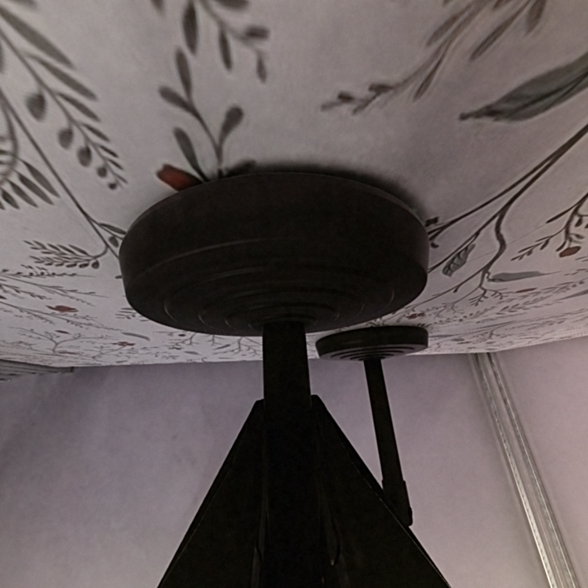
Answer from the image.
Taken left-right from the claw, the black round-base stand located at 341,348 is located 0.053 meters right.
For the fingertips to be even with the black round-base stand located at 341,348, the arm must advance 0.099 meters.
